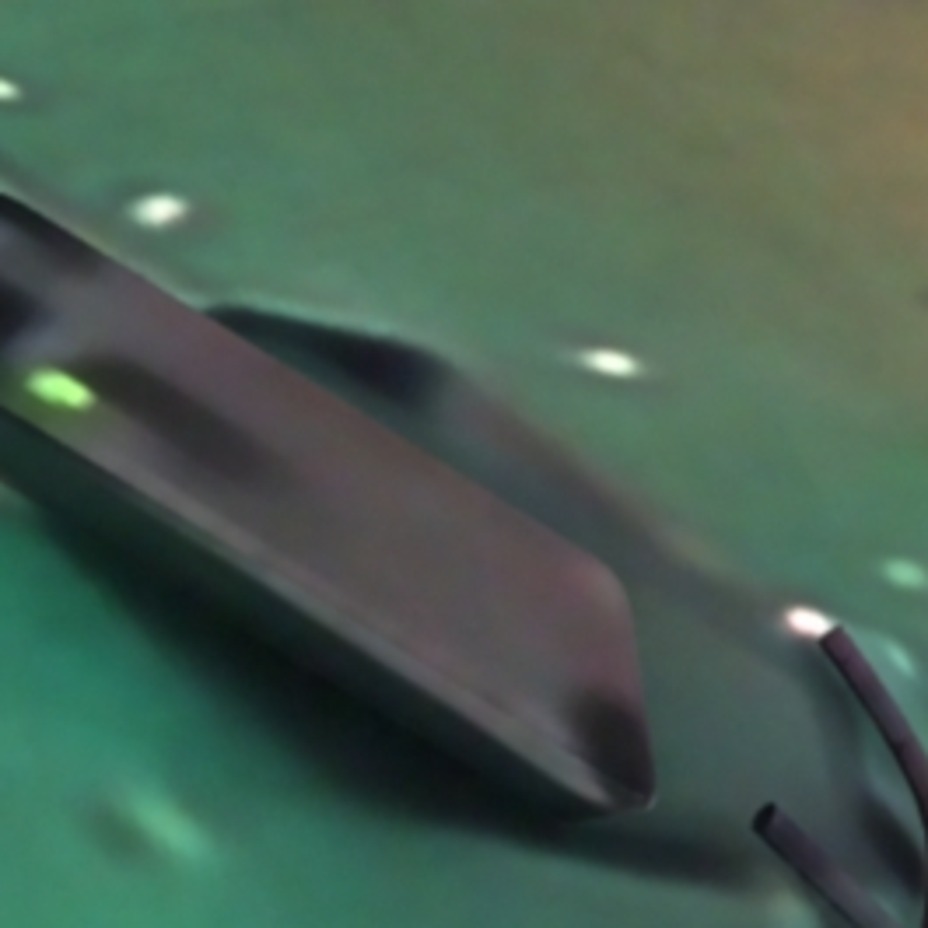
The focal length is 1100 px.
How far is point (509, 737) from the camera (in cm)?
19.5
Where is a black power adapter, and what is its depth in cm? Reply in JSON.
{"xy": [19, 320], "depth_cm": 18.2}
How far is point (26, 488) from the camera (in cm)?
19.9
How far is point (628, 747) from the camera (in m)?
0.20
